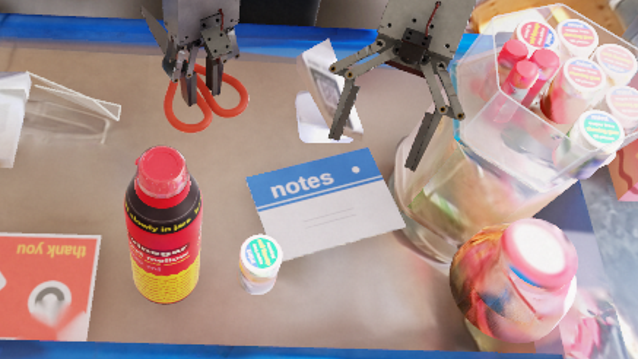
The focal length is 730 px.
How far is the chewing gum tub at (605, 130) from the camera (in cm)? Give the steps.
True size ≈ 5.0 cm
Edge pixels: (570, 128), (604, 160)
Apparent size = √((604 - 570)² + (160 - 128)²) = 47 px
Depth = focal length · true size / apparent size = 730 · 5.0 / 47 = 77.7 cm
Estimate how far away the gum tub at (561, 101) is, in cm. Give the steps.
True size ≈ 8.3 cm
Edge pixels: (550, 119), (593, 61)
Apparent size = √((593 - 550)² + (119 - 61)²) = 72 px
Depth = focal length · true size / apparent size = 730 · 8.3 / 72 = 84.2 cm
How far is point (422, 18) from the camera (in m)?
0.725
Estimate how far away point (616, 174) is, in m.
2.009
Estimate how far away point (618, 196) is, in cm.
199.6
